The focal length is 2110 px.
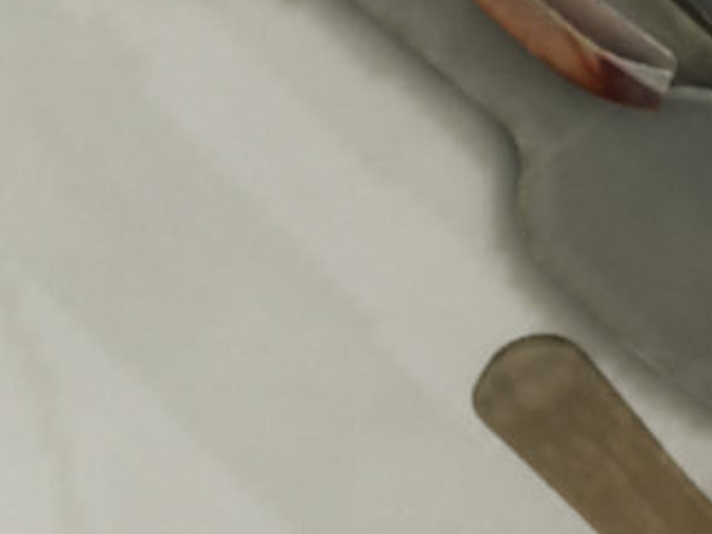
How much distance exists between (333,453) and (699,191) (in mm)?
101

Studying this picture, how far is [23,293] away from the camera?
1.464 ft

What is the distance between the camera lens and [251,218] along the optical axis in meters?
0.44

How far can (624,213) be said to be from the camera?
1.406ft

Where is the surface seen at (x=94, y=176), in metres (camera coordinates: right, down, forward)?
(-0.054, -0.019, 0.435)

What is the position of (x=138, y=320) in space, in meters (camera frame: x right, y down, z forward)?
(-0.046, 0.011, 0.450)

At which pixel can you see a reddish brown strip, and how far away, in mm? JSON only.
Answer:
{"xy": [524, 18], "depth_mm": 405}

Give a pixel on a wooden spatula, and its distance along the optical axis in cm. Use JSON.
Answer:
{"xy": [577, 415], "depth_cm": 46.2}

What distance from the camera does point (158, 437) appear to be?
463mm

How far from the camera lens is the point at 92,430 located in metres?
0.46

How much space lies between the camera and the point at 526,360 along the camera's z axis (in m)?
0.46

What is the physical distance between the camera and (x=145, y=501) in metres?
0.47

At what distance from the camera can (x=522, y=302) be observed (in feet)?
1.48
